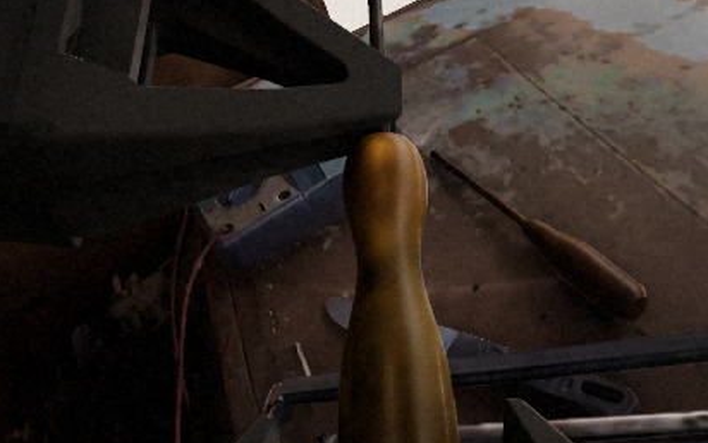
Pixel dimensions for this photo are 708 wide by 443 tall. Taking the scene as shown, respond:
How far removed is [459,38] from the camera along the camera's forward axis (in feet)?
1.746

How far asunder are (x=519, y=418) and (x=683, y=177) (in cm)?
30.1

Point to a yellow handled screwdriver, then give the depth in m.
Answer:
[413, 390], 0.112 m

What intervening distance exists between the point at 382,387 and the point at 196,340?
18.94 inches

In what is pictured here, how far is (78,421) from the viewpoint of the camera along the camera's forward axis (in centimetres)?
55.8

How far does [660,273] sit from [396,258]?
23.3 cm

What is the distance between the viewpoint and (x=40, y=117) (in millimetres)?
97

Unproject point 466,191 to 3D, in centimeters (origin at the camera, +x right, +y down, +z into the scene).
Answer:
(7.6, -2.0, 39.0)

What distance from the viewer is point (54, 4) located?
0.103 metres

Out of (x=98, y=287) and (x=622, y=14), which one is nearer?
(x=622, y=14)

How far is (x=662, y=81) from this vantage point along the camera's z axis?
0.404m

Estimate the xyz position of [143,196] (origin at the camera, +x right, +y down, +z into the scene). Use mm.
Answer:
(-45, -5, 127)

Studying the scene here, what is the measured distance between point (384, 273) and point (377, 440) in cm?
3.3

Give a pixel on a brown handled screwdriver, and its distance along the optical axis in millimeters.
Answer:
(559, 251), 305 millimeters

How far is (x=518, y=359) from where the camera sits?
0.246 meters

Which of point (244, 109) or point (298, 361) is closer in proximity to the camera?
point (244, 109)

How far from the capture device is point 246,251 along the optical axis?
0.380 meters

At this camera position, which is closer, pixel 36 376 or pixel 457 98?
pixel 457 98

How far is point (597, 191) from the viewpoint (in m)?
0.353
